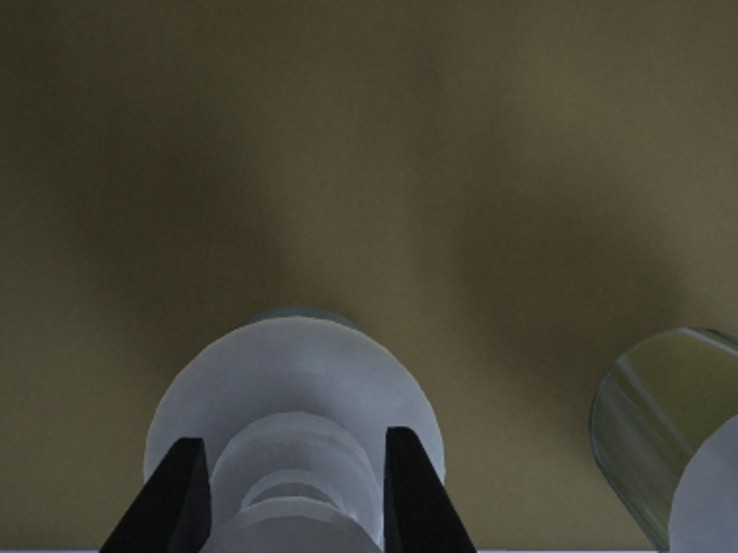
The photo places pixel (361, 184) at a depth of 259 millimetres.
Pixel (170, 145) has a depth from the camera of 256 millimetres.
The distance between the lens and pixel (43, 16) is 250 millimetres.
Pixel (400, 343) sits 265 millimetres from the camera.
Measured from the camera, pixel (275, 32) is 253 millimetres away.
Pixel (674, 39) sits 256 millimetres from the camera.
